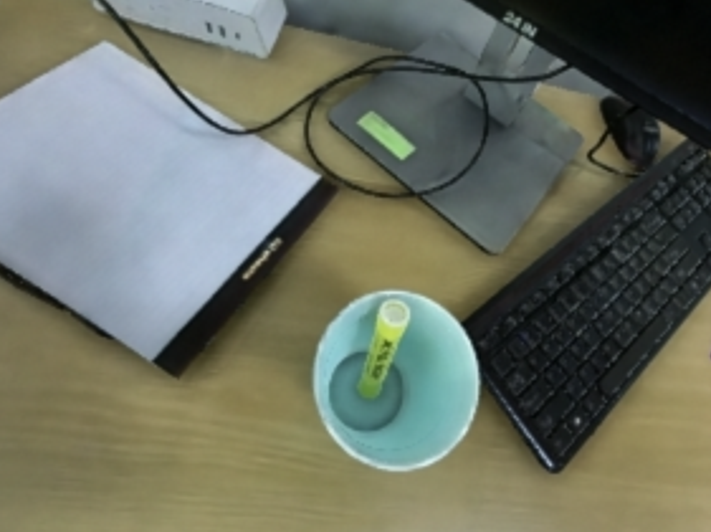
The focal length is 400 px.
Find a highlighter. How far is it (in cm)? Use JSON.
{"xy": [378, 358], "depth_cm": 26.7}
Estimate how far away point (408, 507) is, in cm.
30.0
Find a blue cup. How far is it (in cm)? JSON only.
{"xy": [433, 376], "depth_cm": 28.0}
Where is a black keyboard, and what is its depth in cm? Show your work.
Position in the image: (643, 290)
Edges: (564, 235), (661, 349)
Size in the image = sqrt((661 - 564)^2 + (349 - 235)^2) = 150 px
Physical size: about 14.1 cm
Depth = focal length * physical size / size in the image = 400 * 14.1 / 150 = 37.6 cm
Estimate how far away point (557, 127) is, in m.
0.503
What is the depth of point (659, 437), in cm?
36.4
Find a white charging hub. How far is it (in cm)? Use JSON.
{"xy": [251, 21], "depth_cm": 41.4}
